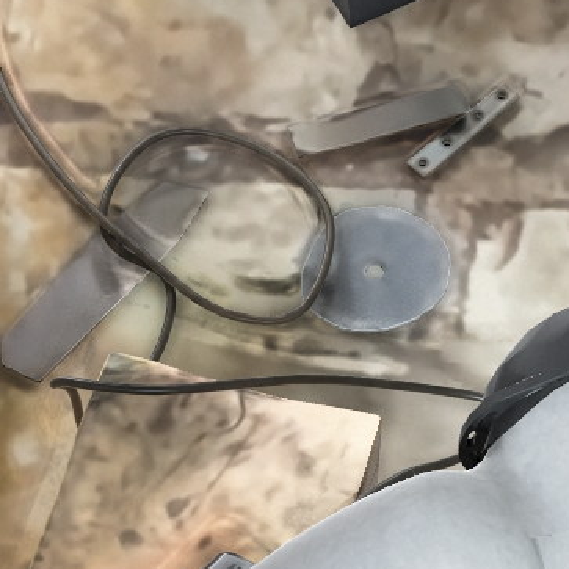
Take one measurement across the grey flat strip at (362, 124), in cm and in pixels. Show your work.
True size ~ 12.9 cm
Endpoints: (293, 143), (466, 97)
Size in pixels = sqrt((466 - 293)**2 + (143 - 97)**2) = 179 px
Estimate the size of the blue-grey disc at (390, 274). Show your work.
True size ~ 8.3 cm
Endpoints: (332, 259), (446, 290)
Size in pixels = sqrt((446 - 332)**2 + (290 - 259)**2) = 118 px
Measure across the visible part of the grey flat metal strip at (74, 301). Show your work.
True size ~ 11.2 cm
Endpoints: (9, 369), (119, 257)
Size in pixels = sqrt((119 - 9)**2 + (369 - 257)**2) = 157 px
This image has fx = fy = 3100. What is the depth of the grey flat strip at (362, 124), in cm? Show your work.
Distance = focal length * true size / size in pixels = 3100 * 12.9 / 179 = 223.4 cm
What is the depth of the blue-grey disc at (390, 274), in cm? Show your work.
Distance = focal length * true size / size in pixels = 3100 * 8.3 / 118 = 218.1 cm
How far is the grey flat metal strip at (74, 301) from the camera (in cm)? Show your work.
Distance = focal length * true size / size in pixels = 3100 * 11.2 / 157 = 221.1 cm
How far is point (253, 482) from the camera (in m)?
1.904
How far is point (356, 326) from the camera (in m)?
2.115
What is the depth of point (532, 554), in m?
1.256
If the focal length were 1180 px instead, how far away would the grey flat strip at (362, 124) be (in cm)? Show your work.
Distance = focal length * true size / size in pixels = 1180 * 12.9 / 179 = 85.0 cm
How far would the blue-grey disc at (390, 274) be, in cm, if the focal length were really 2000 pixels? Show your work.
Distance = focal length * true size / size in pixels = 2000 * 8.3 / 118 = 140.7 cm
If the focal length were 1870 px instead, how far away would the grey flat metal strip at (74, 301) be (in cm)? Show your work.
Distance = focal length * true size / size in pixels = 1870 * 11.2 / 157 = 133.4 cm
